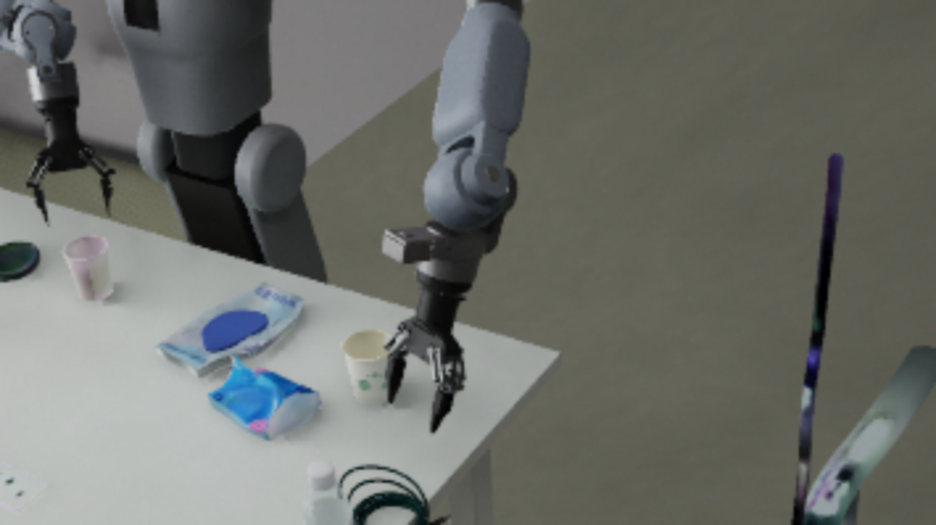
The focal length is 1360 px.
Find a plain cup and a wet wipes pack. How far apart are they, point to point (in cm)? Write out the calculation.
Plain cup: at (83, 251), depth ≈ 221.0 cm
Wet wipes pack: at (259, 312), depth ≈ 208.6 cm
Gap in the image plane ≈ 30.7 cm
Depth gap = 221.0 - 208.6 = 12.4 cm
Total distance = √(gap in the image plane² + depth gap²) = √(30.7² + 12.4²) = 33.1 cm
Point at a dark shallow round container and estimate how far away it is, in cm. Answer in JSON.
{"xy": [9, 257], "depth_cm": 232.1}
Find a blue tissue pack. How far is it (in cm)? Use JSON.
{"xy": [270, 404], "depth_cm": 186.3}
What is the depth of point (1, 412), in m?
1.988
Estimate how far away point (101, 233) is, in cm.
237.6
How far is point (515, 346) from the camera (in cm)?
196.1
